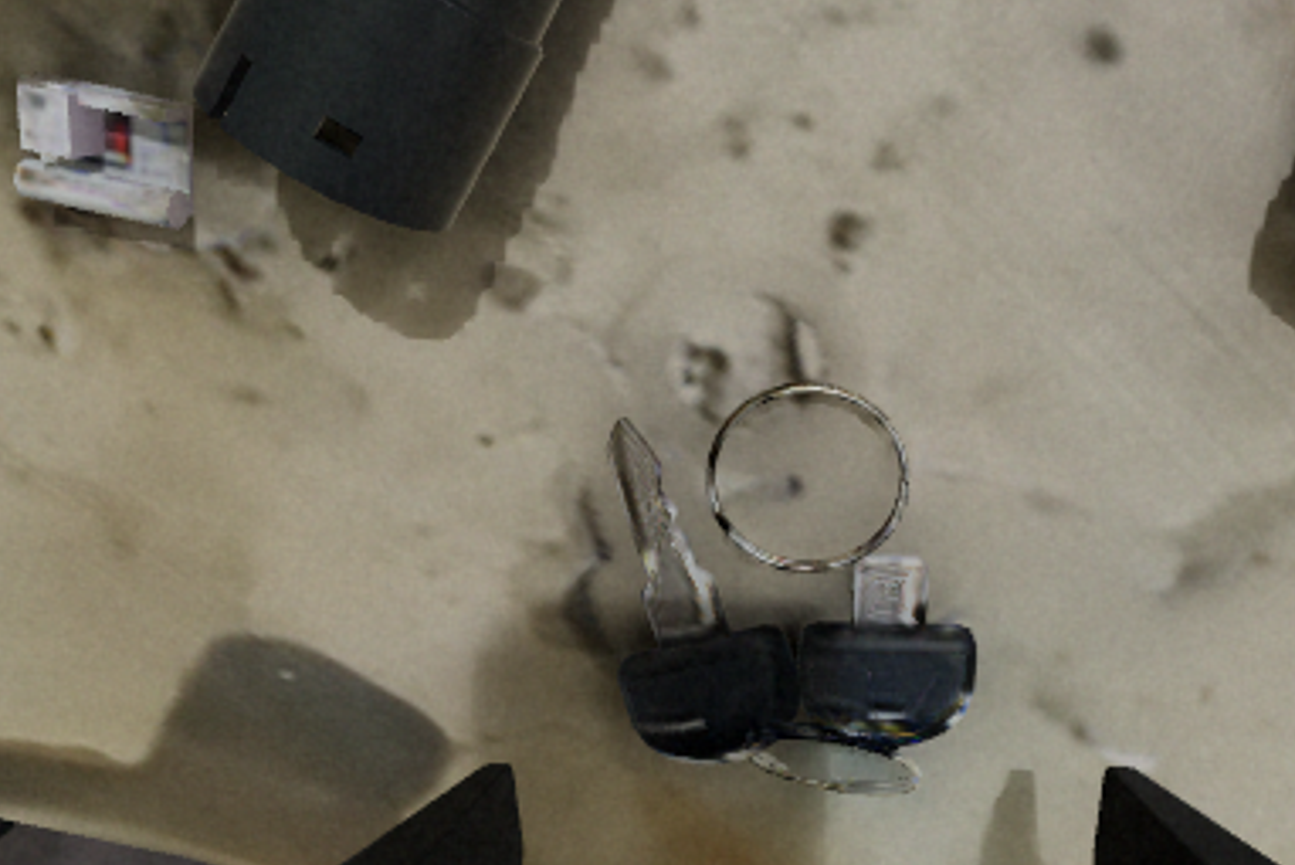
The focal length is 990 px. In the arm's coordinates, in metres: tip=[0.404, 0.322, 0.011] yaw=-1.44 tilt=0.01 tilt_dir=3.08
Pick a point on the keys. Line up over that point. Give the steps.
Keys: at (920, 680)
Going straight down, the gripper lands at: (806, 726)
Error right in the image ≈ 0.015 m
Error up in the image ≈ 0.002 m
Image right, in the arm's axes = (cos(yaw), sin(yaw)) = (cos(-1.44), sin(-1.44)) = (0.130, -0.991)
Image up, in the arm's axes = (-sin(yaw), cos(yaw)) = (0.991, 0.130)
Move = error right × image right + error up × image up = 0.015 × (0.130, -0.991) + 0.002 × (0.991, 0.130) = (0.004, -0.015) m
New position = tip + move = (0.404, 0.322) + (0.004, -0.015) = (0.408, 0.307) m
Length of the move = √(0.004² + (-0.015)²) = 0.016 m
Lined up before moving (within 0.02 m)? 0.016 < 0.02, so yes
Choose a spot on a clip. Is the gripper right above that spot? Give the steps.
Clip: at (133, 154)
Going straight down, the gripper lands at: (806, 726)
Error right in the image ≈ -0.073 m
Error up in the image ≈ 0.068 m
Image right, in the arm's axes = (cos(yaw), sin(yaw)) = (cos(-1.44), sin(-1.44)) = (0.130, -0.991)
Image up, in the arm's axes = (-sin(yaw), cos(yaw)) = (0.991, 0.130)
Move = error right × image right + error up × image up = -0.073 × (0.130, -0.991) + 0.068 × (0.991, 0.130) = (0.058, 0.081) m
New position = tip + move = (0.404, 0.322) + (0.058, 0.081) = (0.462, 0.403) m
Length of the move = √(0.058² + 0.081²) = 0.100 m
Lined up (within 0.02 m)? 0.100 ≥ 0.02, so no
